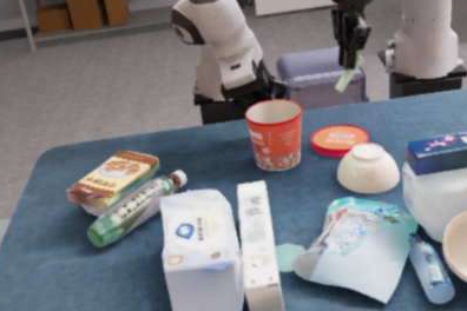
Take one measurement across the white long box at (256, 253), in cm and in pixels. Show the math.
Actual size ~ 4.9 cm
Opposite edges: (241, 256), (275, 251)
Size in pixels = sqrt((275 - 241)**2 + (256 - 251)**2) = 34 px
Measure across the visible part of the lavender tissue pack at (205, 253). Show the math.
Actual size ~ 10.9 cm
Opposite edges: (162, 259), (239, 250)
Size in pixels = sqrt((239 - 162)**2 + (259 - 250)**2) = 78 px
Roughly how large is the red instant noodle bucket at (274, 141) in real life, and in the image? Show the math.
Actual size ~ 14.6 cm
Opposite edges: (273, 100), (273, 170)
Size in pixels = 170 - 100 = 70 px
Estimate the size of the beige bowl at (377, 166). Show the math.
Actual size ~ 10.4 cm
Opposite edges: (338, 168), (397, 168)
Size in pixels = 397 - 338 = 59 px
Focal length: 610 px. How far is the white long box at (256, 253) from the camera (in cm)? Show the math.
Depth = focal length * actual size / size in pixels = 610 * 4.9 / 34 = 87.9 cm
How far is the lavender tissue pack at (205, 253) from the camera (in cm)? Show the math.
Depth = focal length * actual size / size in pixels = 610 * 10.9 / 78 = 85.2 cm
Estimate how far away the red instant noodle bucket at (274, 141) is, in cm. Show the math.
Depth = focal length * actual size / size in pixels = 610 * 14.6 / 70 = 127.2 cm
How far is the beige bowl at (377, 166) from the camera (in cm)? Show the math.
Depth = focal length * actual size / size in pixels = 610 * 10.4 / 59 = 107.5 cm
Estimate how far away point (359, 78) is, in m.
1.54
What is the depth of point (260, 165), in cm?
122.7
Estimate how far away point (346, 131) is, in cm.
129.2
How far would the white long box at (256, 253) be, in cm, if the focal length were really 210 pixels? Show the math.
Depth = focal length * actual size / size in pixels = 210 * 4.9 / 34 = 30.3 cm
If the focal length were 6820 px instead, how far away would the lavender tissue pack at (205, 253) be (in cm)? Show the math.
Depth = focal length * actual size / size in pixels = 6820 * 10.9 / 78 = 953.1 cm
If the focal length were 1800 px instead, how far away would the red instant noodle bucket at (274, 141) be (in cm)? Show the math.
Depth = focal length * actual size / size in pixels = 1800 * 14.6 / 70 = 375.4 cm
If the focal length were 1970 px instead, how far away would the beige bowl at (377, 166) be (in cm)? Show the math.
Depth = focal length * actual size / size in pixels = 1970 * 10.4 / 59 = 347.3 cm
